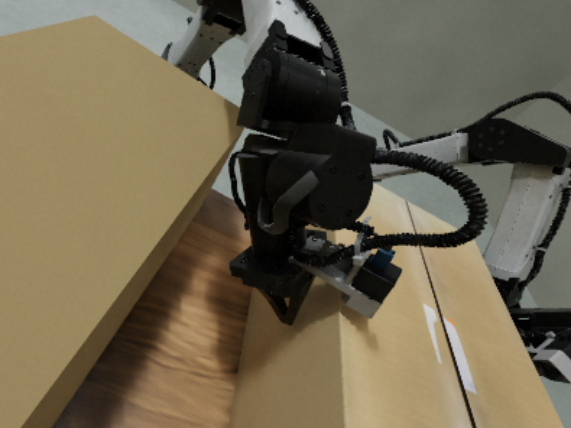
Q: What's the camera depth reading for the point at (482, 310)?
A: 479 millimeters
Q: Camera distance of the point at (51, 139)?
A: 258 millimeters
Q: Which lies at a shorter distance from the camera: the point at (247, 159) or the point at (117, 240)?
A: the point at (117, 240)
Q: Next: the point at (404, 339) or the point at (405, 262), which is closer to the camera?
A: the point at (404, 339)
